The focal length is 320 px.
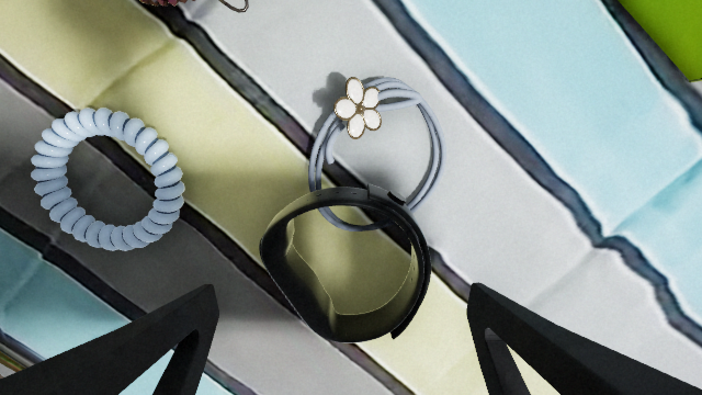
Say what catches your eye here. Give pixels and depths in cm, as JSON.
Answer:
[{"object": "grey flower hair tie", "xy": [353, 105], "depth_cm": 10.3}, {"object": "black wristband", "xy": [278, 254], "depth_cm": 10.9}, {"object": "blue spiral hair tie", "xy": [71, 125], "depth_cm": 10.9}]

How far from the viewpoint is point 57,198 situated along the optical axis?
116 mm

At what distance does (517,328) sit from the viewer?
3.17 inches

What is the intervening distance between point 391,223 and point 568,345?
69mm

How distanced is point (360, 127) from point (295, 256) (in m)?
0.053

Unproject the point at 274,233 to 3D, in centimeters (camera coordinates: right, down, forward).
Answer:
(-2.5, 1.2, 10.7)

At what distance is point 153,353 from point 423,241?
8.2 cm

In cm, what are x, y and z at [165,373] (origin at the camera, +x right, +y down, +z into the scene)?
(-5.3, 5.0, 9.1)

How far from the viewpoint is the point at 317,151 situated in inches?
4.54

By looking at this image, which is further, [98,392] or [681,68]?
[681,68]

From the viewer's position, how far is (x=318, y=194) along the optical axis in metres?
0.110

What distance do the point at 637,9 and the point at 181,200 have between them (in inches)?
6.67

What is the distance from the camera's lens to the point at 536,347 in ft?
0.239

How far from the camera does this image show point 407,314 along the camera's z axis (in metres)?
0.118

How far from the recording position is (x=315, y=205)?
0.104 m

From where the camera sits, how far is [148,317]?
0.264 ft

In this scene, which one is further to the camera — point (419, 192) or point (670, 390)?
point (419, 192)
